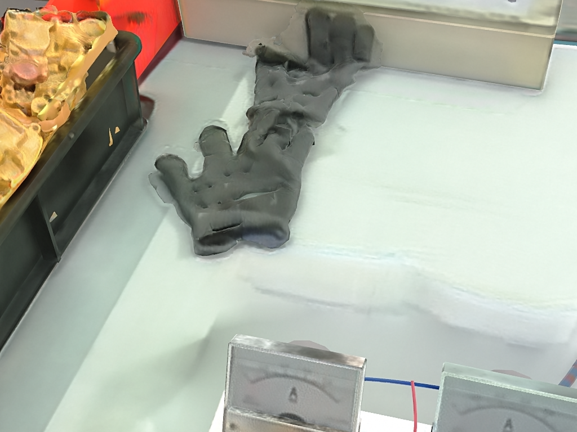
The real-world distance between the golden-yellow irregular chunk near [84, 30] and the spot at pixel [319, 375] is approximately 411 mm.
In camera coordinates, the golden-yellow irregular chunk near [84, 30] has a depth of 599 mm.
Along the camera's viewing axis, the spot at pixel [340, 59] is 712 mm out.
